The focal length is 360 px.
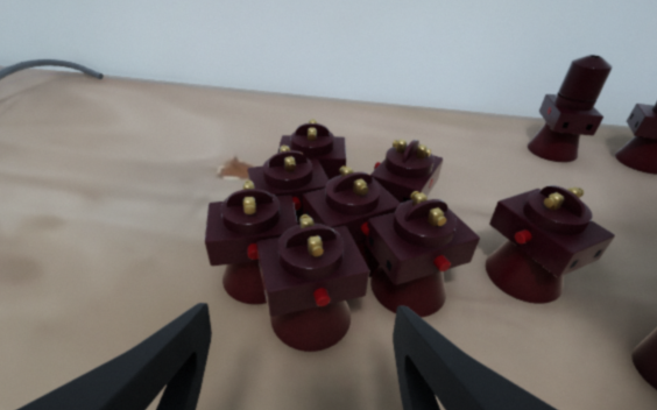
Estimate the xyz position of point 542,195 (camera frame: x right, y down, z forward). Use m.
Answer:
(0.117, -0.005, 0.203)

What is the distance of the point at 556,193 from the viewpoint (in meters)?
0.190

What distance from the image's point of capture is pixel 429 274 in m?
0.186

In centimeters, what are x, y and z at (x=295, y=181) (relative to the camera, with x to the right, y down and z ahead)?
(-1.9, -1.4, 21.1)

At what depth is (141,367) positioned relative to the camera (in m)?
0.071

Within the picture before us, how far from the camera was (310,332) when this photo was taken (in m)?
0.177

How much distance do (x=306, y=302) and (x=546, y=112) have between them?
12.12 inches

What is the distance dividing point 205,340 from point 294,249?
61 millimetres

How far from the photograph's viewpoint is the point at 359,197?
0.640 ft

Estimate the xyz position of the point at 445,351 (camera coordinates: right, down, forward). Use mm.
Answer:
(27, 33, 83)

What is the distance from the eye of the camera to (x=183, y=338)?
0.297 ft

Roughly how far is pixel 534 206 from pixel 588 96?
0.186 meters

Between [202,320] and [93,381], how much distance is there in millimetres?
41

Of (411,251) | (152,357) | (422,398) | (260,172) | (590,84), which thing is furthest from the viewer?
(590,84)

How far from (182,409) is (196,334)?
1.9 cm

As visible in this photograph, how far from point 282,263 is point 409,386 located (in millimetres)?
79

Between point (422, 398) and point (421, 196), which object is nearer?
point (422, 398)

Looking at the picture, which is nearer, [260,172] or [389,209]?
[389,209]

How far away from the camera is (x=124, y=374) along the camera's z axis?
0.068 m

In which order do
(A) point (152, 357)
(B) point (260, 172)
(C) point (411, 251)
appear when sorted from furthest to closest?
1. (B) point (260, 172)
2. (C) point (411, 251)
3. (A) point (152, 357)

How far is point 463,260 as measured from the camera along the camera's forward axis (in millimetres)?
191

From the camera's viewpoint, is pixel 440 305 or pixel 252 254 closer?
pixel 252 254

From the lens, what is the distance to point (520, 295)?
21.3cm
